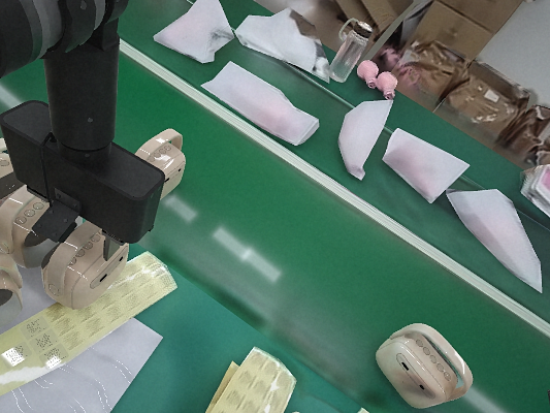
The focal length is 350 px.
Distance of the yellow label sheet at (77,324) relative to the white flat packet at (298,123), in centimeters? 64.5
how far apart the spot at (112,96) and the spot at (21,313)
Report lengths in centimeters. 34.3
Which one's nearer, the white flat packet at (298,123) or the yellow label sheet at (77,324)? yellow label sheet
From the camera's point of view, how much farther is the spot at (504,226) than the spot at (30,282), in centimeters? 49.7
